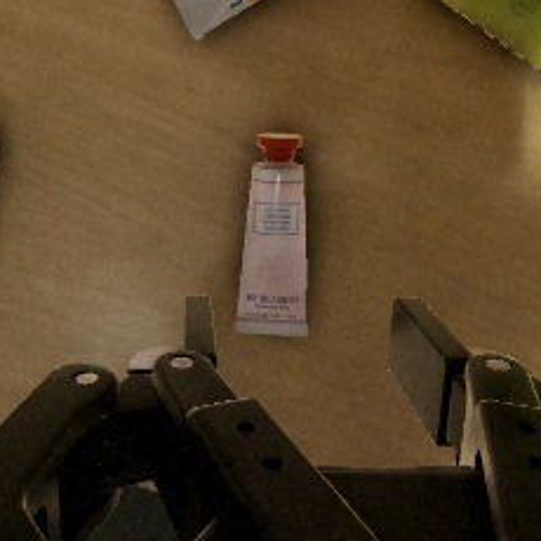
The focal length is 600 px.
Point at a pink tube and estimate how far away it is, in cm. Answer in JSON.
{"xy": [271, 208], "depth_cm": 22.3}
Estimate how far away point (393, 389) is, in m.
0.25
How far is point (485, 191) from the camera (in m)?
0.24
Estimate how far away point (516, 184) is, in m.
0.24
